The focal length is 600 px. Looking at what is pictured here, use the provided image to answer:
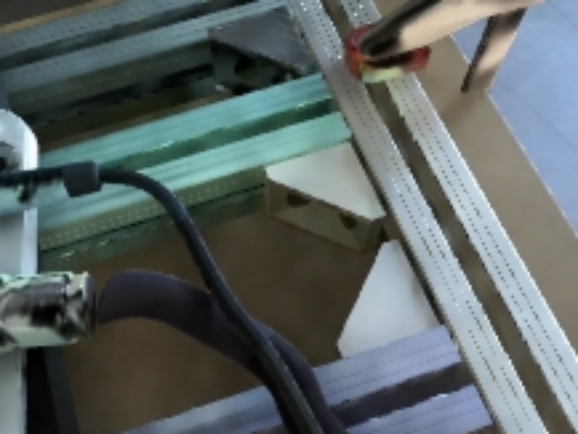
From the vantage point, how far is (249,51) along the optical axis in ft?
0.913

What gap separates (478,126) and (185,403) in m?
0.194

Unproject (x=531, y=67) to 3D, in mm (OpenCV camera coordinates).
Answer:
(482, -292, 1297)

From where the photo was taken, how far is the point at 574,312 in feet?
0.863

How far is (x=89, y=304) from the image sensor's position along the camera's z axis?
17.9cm

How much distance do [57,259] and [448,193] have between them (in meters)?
0.166

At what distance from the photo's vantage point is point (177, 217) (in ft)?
0.644

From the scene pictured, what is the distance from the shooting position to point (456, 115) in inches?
12.38

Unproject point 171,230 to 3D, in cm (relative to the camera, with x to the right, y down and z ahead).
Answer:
(-5.3, 0.7, 26.9)

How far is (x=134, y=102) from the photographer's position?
0.301 meters

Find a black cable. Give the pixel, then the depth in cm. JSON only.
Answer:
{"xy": [275, 366], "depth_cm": 16.7}

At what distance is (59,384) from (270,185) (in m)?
0.116

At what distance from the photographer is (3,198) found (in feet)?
0.660

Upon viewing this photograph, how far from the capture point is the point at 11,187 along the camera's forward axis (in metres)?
0.201
